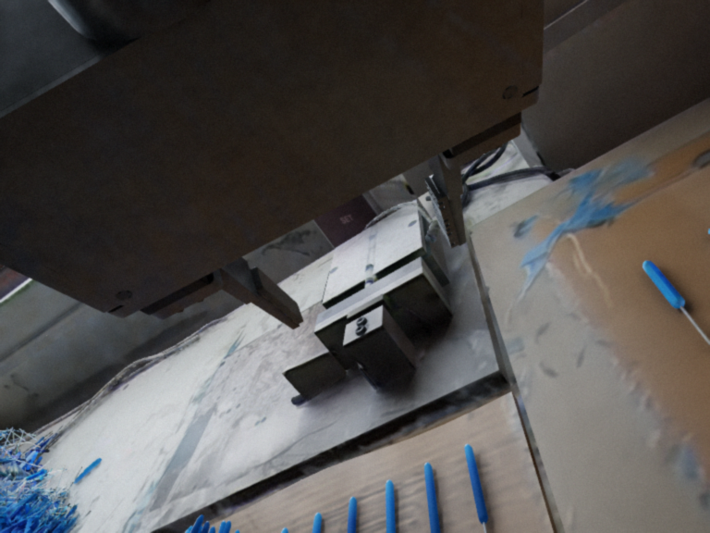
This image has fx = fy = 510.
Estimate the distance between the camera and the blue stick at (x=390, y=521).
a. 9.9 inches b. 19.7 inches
a. 9.9 inches
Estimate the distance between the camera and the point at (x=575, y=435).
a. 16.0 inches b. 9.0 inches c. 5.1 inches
b. 9.0 inches
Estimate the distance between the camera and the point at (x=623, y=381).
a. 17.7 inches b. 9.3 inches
b. 9.3 inches
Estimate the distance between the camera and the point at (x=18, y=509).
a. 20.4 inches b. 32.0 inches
a. 20.4 inches
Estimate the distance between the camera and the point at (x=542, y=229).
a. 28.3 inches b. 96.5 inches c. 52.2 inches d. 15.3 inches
d. 15.3 inches
